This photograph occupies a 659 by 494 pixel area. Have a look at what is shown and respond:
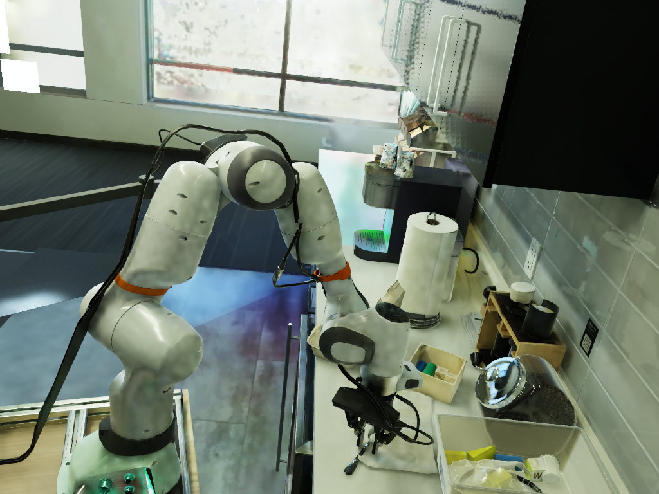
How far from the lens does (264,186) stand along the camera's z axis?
911 millimetres

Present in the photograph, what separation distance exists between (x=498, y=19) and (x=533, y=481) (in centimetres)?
96.4

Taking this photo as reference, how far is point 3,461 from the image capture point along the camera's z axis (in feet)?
3.763

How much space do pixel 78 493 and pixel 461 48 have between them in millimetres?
1249

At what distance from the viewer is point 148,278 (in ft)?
3.100

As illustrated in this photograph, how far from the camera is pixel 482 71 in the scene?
1203mm

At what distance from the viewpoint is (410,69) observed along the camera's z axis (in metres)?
2.090

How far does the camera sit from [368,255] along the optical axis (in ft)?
7.005

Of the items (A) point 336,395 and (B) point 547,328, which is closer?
(A) point 336,395

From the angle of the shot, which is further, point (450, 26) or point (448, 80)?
point (448, 80)

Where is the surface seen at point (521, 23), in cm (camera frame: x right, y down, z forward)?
(33.3, -38.8, 100.6)

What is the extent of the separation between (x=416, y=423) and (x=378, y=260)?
0.853 metres

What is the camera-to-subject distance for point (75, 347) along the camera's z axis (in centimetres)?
100.0

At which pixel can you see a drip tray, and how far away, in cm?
[363,247], 214.8 cm

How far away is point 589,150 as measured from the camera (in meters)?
1.108

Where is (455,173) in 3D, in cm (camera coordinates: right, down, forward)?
(47.7, -27.5, 218.6)

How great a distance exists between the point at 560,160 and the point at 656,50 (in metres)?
0.244

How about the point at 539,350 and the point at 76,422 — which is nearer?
the point at 76,422
